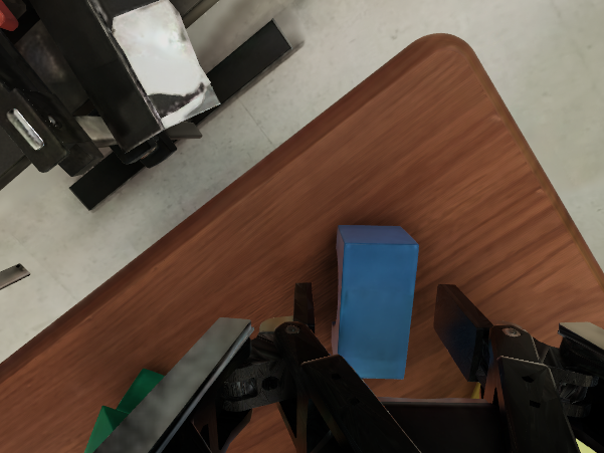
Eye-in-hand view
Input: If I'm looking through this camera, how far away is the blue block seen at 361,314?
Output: Its depth is about 15.2 cm.
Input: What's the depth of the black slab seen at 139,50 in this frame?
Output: The camera is 18.1 cm from the black slab seen at 139,50.
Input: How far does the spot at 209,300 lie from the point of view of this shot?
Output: 18.2 cm.
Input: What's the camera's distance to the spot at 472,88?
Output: Depth: 15.9 cm.
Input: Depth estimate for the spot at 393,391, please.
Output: 19.5 cm, roughly.
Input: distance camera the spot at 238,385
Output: Somewhere near 11.1 cm.
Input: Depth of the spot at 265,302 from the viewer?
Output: It's roughly 18.3 cm from the lens.
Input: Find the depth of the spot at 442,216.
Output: 17.2 cm, roughly.
